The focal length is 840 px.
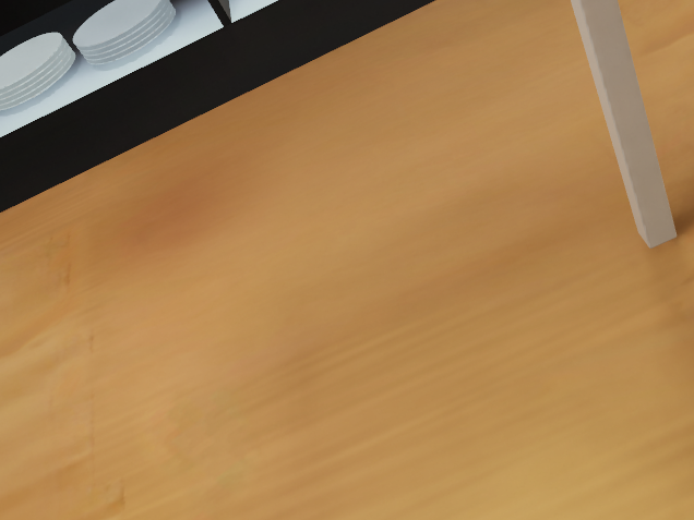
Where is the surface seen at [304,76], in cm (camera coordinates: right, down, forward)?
(-9.3, -41.0, 189.3)

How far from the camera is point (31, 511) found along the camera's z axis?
127.2 cm

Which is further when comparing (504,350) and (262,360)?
(262,360)

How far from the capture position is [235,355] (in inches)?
51.96

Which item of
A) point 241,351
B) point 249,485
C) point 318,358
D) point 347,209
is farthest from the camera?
point 347,209

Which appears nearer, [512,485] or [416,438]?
[512,485]

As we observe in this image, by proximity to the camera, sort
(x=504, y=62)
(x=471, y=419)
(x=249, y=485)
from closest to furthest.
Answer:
(x=471, y=419) → (x=249, y=485) → (x=504, y=62)

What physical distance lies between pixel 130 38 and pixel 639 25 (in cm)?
109.4

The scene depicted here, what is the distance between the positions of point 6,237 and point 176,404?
0.864 metres

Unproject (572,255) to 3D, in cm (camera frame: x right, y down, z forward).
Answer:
(31.4, -0.6, 115.7)

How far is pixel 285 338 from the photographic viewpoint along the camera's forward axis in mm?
1298

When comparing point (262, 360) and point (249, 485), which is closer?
point (249, 485)

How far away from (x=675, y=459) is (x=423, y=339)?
390mm

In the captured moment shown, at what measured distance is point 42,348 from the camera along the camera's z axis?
1566 mm

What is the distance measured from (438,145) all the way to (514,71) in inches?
8.71

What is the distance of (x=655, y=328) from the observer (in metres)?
1.011

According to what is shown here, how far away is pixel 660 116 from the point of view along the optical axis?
1282 mm

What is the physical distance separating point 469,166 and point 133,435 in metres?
0.678

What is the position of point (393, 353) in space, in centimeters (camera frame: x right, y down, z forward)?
(6.5, 13.0, 117.6)

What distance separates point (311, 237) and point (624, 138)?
61.9 cm

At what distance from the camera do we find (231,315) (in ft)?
4.575

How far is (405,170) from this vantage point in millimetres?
1473

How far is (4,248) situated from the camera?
1912 mm
